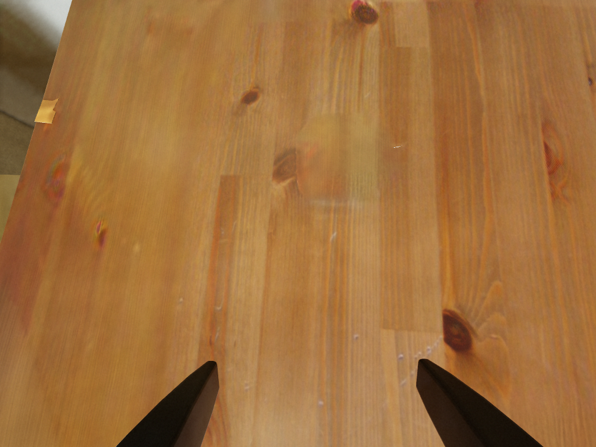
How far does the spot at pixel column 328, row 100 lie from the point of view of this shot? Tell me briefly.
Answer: Roughly 8.5 inches from the viewpoint.
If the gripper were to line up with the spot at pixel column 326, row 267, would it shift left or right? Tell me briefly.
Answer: Right!
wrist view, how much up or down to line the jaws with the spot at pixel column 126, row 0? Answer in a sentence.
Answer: It's 10.2 inches up.
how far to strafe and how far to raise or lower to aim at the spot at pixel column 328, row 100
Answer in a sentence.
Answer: Move 0.8 inches right and 5.7 inches up to align with the spot at pixel column 328, row 100.
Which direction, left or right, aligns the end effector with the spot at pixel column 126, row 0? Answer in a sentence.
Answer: That's left.
